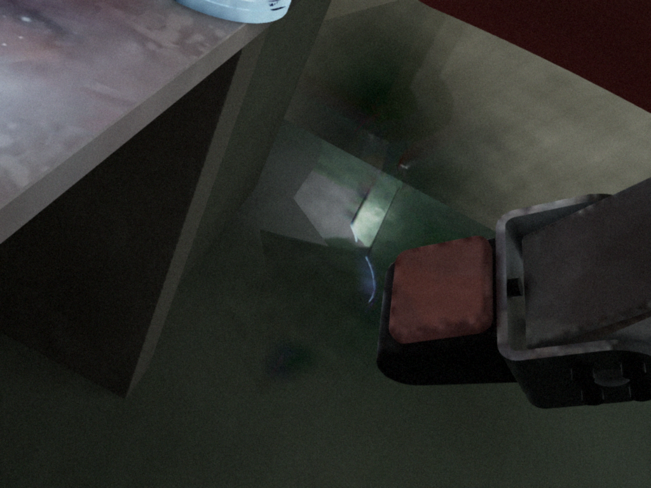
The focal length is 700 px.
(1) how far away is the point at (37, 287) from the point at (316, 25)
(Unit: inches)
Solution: Looks like 33.0 inches.
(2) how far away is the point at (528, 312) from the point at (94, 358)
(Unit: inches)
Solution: Looks like 49.9 inches.
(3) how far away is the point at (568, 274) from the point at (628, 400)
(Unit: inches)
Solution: Looks like 1.0 inches.
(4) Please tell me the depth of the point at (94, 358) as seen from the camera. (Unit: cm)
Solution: 129.2 centimetres.
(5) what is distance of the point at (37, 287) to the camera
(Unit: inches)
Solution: 48.4 inches.
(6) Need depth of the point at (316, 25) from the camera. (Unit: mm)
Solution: I'd say 1589 millimetres.
